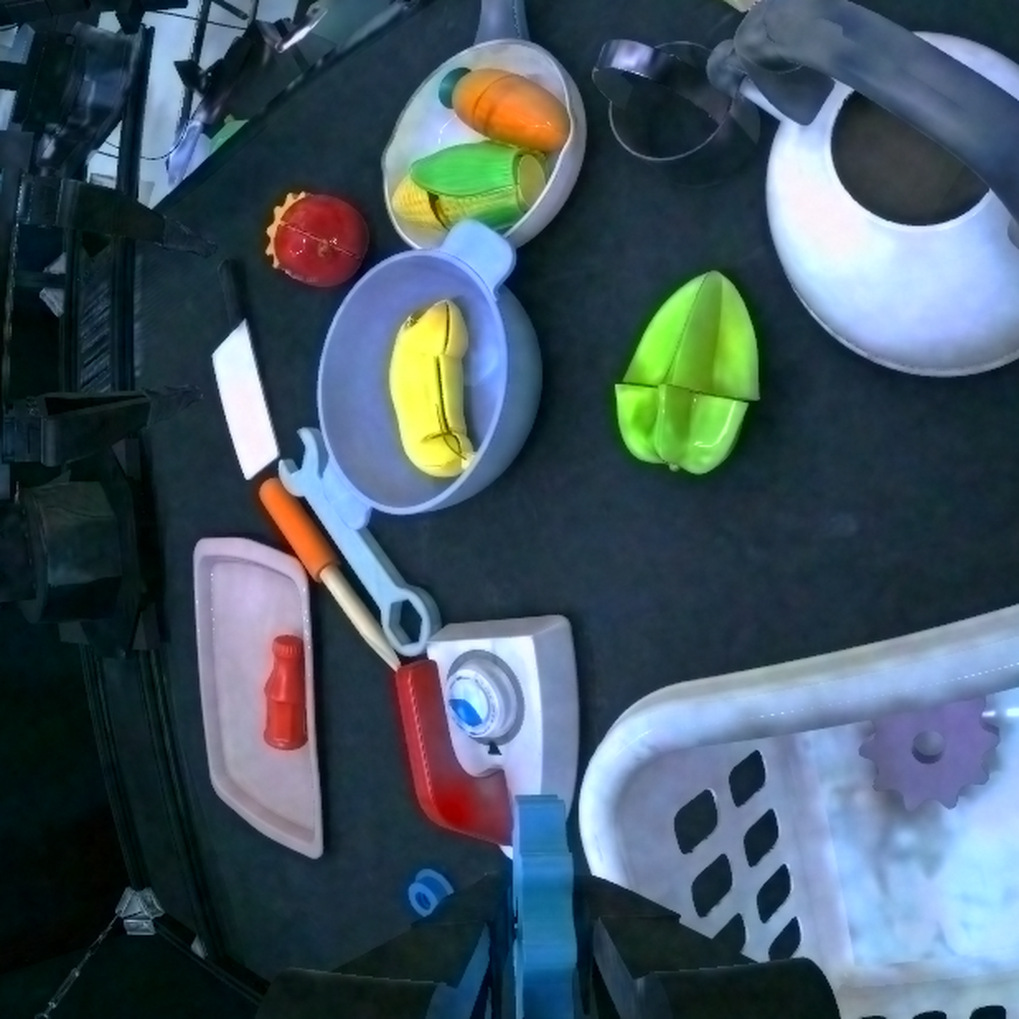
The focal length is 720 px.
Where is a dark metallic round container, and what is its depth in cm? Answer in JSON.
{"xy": [630, 126], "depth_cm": 28.2}
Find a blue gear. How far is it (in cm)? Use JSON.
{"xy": [535, 958], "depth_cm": 10.2}
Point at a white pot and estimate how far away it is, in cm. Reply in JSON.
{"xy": [889, 142], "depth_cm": 23.1}
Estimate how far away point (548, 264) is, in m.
0.332
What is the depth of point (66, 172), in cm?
70.8
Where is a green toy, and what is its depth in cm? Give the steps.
Pixel: (681, 426)
Opposite edges: (666, 464), (683, 389)
Size in the image = sqrt((683 - 666)^2 + (464 - 389)^2) = 77 px
Actual size: about 2.8 cm
Distance from the camera = focal length * actual size / size in the image = 720 * 2.8 / 77 = 26.2 cm
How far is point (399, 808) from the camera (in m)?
0.408
